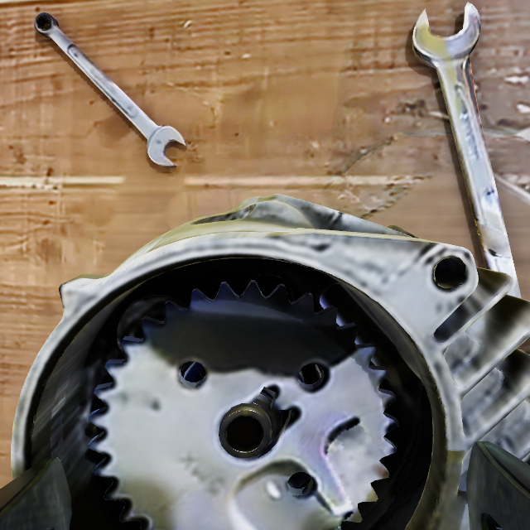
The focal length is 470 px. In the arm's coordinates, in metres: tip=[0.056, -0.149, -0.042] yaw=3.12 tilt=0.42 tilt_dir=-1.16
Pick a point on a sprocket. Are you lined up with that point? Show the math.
Sprocket: pixel (190, 459)
Spot straight below the gripper: (279, 438)
Gap right in the picture ~ -0.021 m
Gap up in the picture ~ -0.003 m
Picture right, in the arm's axes = (cos(yaw), sin(yaw)) = (cos(3.12), sin(3.12)) = (-1.000, 0.022)
Picture up, in the arm's axes = (-sin(yaw), cos(yaw)) = (-0.022, -1.000)
Move = gap right * picture right + gap up * picture up = -0.021 * (-1.000, 0.022) + (-0.003) * (-0.022, -1.000) = (0.021, 0.003) m
Target = tip + move = (0.056, -0.149) + (0.021, 0.003) = (0.077, -0.146) m
Length of the move = sqrt(0.021**2 + 0.003**2) = 0.021 m
Lined up (within 0.02 m)? 0.021 >= 0.02, so no
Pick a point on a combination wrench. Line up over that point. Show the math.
Combination wrench: pixel (480, 198)
Spot straight below the gripper: (279, 438)
Gap right in the picture ~ 0.076 m
Gap up in the picture ~ 0.067 m
Picture right, in the arm's axes = (cos(yaw), sin(yaw)) = (cos(3.12), sin(3.12)) = (-1.000, 0.022)
Picture up, in the arm's axes = (-sin(yaw), cos(yaw)) = (-0.022, -1.000)
Move = gap right * picture right + gap up * picture up = 0.076 * (-1.000, 0.022) + 0.067 * (-0.022, -1.000) = (-0.077, -0.065) m
Target = tip + move = (0.056, -0.149) + (-0.077, -0.065) = (-0.021, -0.214) m
Length of the move = sqrt((-0.077)**2 + (-0.065)**2) = 0.101 m
Lined up already (within 0.02 m)? 0.101 >= 0.02, so no
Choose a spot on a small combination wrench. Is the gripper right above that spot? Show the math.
Small combination wrench: pixel (134, 113)
Spot straight below the gripper: (279, 438)
Gap right in the picture ~ -0.088 m
Gap up in the picture ~ 0.120 m
Picture right, in the arm's axes = (cos(yaw), sin(yaw)) = (cos(3.12), sin(3.12)) = (-1.000, 0.022)
Picture up, in the arm's axes = (-sin(yaw), cos(yaw)) = (-0.022, -1.000)
Move = gap right * picture right + gap up * picture up = -0.088 * (-1.000, 0.022) + 0.120 * (-0.022, -1.000) = (0.085, -0.122) m
Target = tip + move = (0.056, -0.149) + (0.085, -0.122) = (0.141, -0.271) m
Length of the move = sqrt(0.085**2 + (-0.122)**2) = 0.149 m
Lined up (within 0.02 m)? 0.149 >= 0.02, so no
